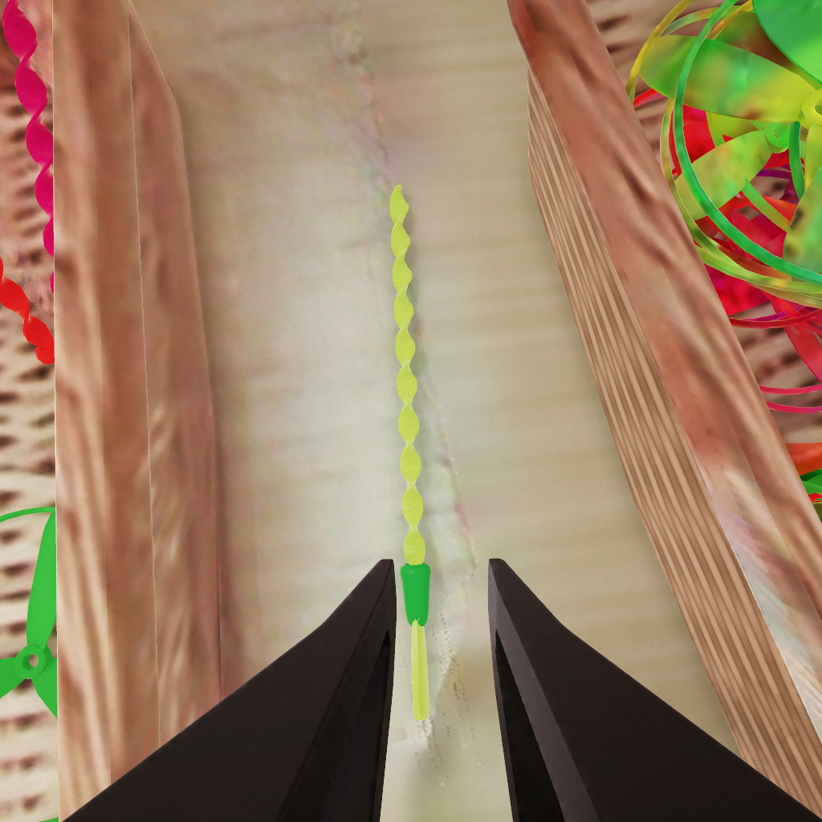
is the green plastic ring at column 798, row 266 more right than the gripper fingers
Yes

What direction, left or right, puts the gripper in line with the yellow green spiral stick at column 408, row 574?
left

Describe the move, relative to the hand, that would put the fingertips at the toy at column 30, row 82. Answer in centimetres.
left 15.5, up 12.0 and forward 12.4

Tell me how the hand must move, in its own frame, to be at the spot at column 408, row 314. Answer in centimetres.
left 1.6, up 2.8 and forward 15.5

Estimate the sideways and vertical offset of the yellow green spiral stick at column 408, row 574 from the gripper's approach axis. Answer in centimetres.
left 1.2 and down 7.0

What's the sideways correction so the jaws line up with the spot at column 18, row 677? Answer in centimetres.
left 17.4

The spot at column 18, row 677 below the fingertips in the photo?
Yes

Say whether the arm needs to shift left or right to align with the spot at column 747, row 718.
right

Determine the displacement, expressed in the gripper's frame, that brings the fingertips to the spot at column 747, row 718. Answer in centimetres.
right 12.3, down 10.8 and forward 5.2

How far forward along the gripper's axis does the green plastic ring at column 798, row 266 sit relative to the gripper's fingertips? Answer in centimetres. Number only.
7.9

